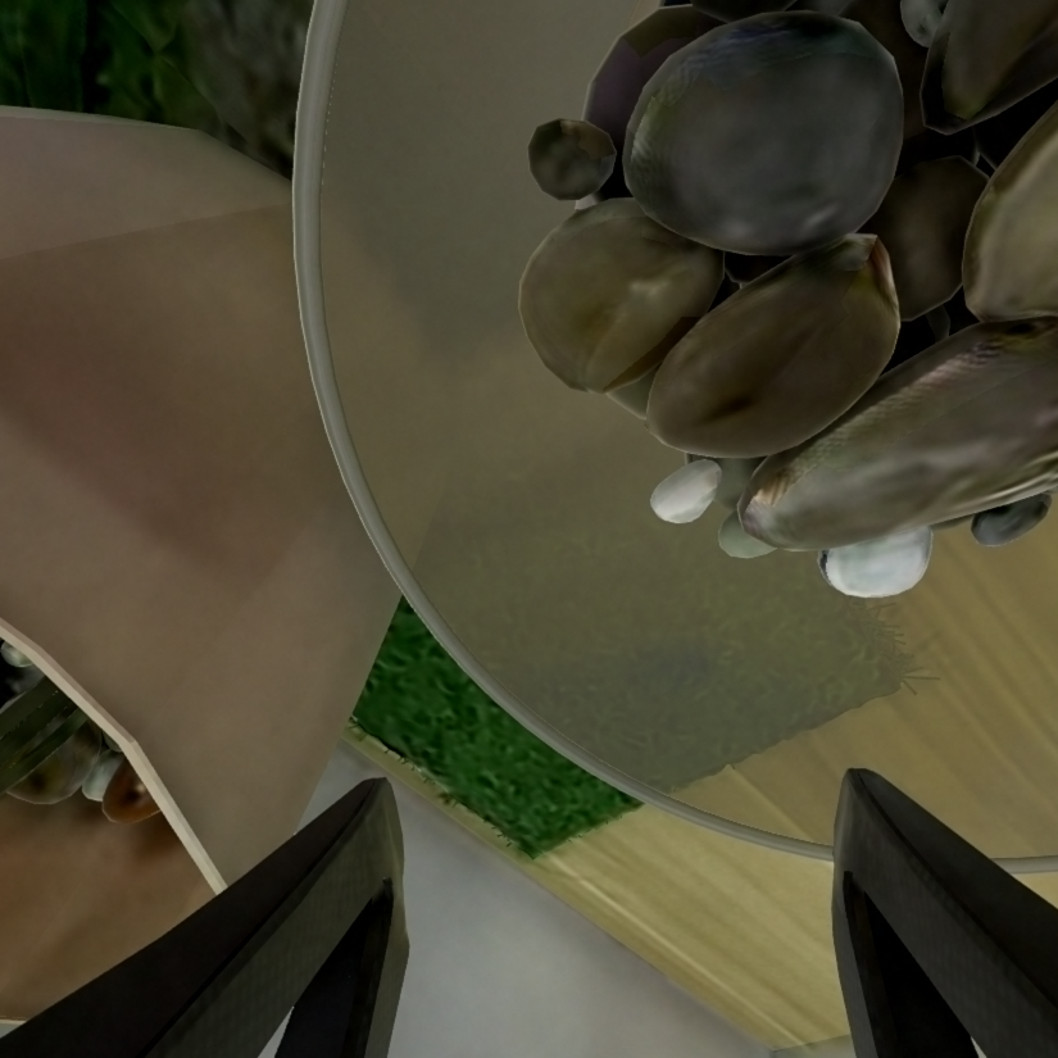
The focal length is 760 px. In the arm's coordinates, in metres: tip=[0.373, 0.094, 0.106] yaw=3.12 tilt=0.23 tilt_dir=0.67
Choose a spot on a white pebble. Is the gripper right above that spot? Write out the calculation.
White pebble: pixel (694, 491)
Going straight down, the gripper lands at: (688, 432)
Gap right in the picture ≈ 0.003 m
Gap up in the picture ≈ -0.007 m
Picture right, in the arm's axes = (cos(yaw), sin(yaw)) = (cos(3.12), sin(3.12)) = (-1.000, 0.022)
Picture up, in the arm's axes = (-sin(yaw), cos(yaw)) = (-0.022, -1.000)
Move = gap right × picture right + gap up × picture up = 0.003 × (-1.000, 0.022) + (-0.007) × (-0.022, -1.000) = (-0.003, 0.007) m
Target = tip + move = (0.373, 0.094) + (-0.003, 0.007) = (0.370, 0.101) m
Distance to move = √((-0.003)² + 0.007²) = 0.008 m
Lined up (within 0.02 m)? 0.008 < 0.02, so yes
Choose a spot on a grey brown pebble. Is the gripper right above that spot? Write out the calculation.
Grey brown pebble: pixel (884, 471)
Going straight down, the gripper lands at: (688, 432)
Gap right in the picture ≈ 0.040 m
Gap up in the picture ≈ 0.012 m (measured in the arm's xy plane; from this camera angle, the point appears below the landing spot)
Picture right, in the arm's axes = (cos(yaw), sin(yaw)) = (cos(3.12), sin(3.12)) = (-1.000, 0.022)
Picture up, in the arm's axes = (-sin(yaw), cos(yaw)) = (-0.022, -1.000)
Move = gap right × picture right + gap up × picture up = 0.040 × (-1.000, 0.022) + 0.012 × (-0.022, -1.000) = (-0.040, -0.011) m
Target = tip + move = (0.373, 0.094) + (-0.040, -0.011) = (0.333, 0.083) m
Distance to move = √((-0.040)² + (-0.011)²) = 0.041 m
Lined up (within 0.02 m)? 0.041 ≥ 0.02, so no
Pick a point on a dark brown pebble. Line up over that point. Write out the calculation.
Dark brown pebble: pixel (840, 337)
Going straight down, the gripper lands at: (688, 432)
Gap right in the picture ≈ 0.026 m
Gap up in the picture ≈ 0.041 m
Picture right, in the arm's axes = (cos(yaw), sin(yaw)) = (cos(3.12), sin(3.12)) = (-1.000, 0.022)
Picture up, in the arm's axes = (-sin(yaw), cos(yaw)) = (-0.022, -1.000)
Move = gap right × picture right + gap up × picture up = 0.026 × (-1.000, 0.022) + 0.041 × (-0.022, -1.000) = (-0.027, -0.040) m
Target = tip + move = (0.373, 0.094) + (-0.027, -0.040) = (0.346, 0.054) m
Distance to move = √((-0.027)² + (-0.040)²) = 0.048 m
Lined up before moving (within 0.02 m)? 0.048 ≥ 0.02, so no
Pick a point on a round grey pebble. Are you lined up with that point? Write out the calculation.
Round grey pebble: pixel (808, 116)
Going straight down, the gripper lands at: (688, 432)
Gap right in the picture ≈ 0.017 m
Gap up in the picture ≈ 0.070 m
Picture right, in the arm's axes = (cos(yaw), sin(yaw)) = (cos(3.12), sin(3.12)) = (-1.000, 0.022)
Picture up, in the arm's axes = (-sin(yaw), cos(yaw)) = (-0.022, -1.000)
Move = gap right × picture right + gap up × picture up = 0.017 × (-1.000, 0.022) + 0.070 × (-0.022, -1.000) = (-0.019, -0.070) m
Target = tip + move = (0.373, 0.094) + (-0.019, -0.070) = (0.354, 0.024) m
Distance to move = √((-0.019)² + (-0.070)²) = 0.073 m
Lined up (within 0.02 m)? 0.073 ≥ 0.02, so no
